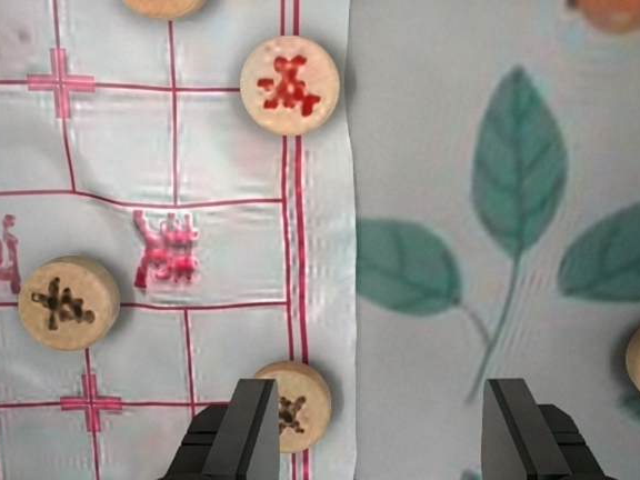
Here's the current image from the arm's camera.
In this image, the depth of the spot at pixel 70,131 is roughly 21.5 cm.
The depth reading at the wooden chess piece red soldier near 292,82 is 20.0 cm.
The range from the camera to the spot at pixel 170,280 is 22.3 cm.
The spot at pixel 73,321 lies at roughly 21.7 cm from the camera.
